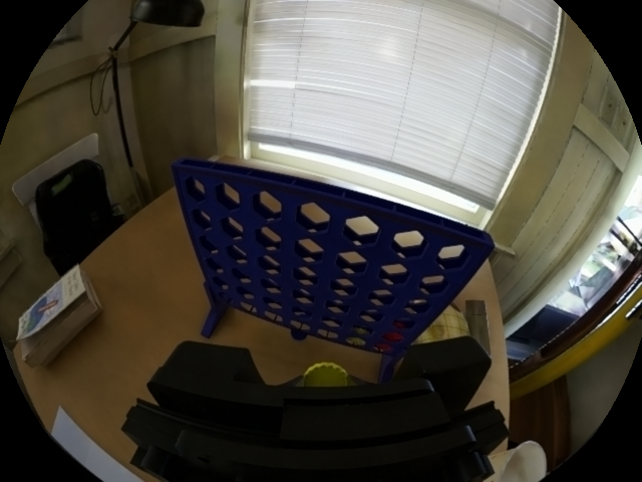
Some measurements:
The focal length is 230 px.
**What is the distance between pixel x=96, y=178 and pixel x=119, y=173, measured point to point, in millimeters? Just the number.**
502

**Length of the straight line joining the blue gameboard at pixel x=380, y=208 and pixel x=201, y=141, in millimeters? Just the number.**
943

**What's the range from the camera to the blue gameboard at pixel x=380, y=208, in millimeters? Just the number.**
138

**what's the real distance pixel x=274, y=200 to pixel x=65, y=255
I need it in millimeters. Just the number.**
772

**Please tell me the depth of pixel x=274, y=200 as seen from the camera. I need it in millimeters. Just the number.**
566

